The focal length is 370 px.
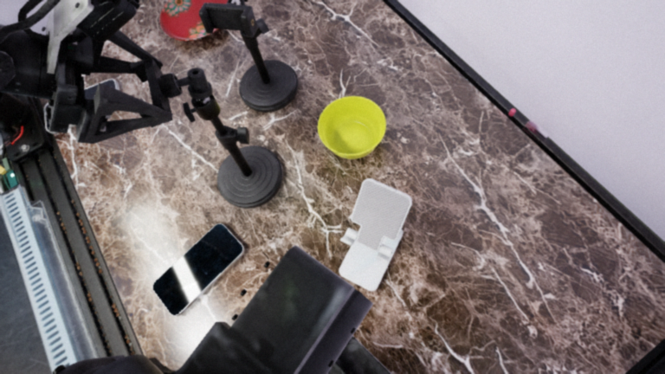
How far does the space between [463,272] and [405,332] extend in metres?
0.124

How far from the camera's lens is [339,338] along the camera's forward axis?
7.50 inches

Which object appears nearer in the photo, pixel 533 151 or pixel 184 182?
pixel 533 151

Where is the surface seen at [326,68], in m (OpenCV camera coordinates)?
(-0.011, -0.231, 0.727)

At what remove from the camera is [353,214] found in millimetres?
481

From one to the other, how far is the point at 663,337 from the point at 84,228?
902 mm

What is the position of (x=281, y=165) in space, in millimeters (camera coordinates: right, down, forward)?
(-89, -37, 656)

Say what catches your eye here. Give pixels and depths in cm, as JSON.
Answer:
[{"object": "white phone stand", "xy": [383, 216], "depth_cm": 46.4}, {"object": "yellow green bowl", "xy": [339, 125], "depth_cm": 66.9}, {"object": "black phone stand", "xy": [280, 89], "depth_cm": 69.7}]

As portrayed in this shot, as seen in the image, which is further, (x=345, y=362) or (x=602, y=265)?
(x=602, y=265)

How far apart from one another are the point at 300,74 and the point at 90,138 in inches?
17.39

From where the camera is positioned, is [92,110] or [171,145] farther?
[171,145]

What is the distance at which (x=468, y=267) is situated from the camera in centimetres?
56.1

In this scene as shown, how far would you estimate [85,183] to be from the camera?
0.682 meters

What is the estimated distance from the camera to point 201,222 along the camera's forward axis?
63.1cm

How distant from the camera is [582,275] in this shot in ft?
1.775

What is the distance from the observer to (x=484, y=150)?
630mm

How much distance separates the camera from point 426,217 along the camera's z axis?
59.6 cm
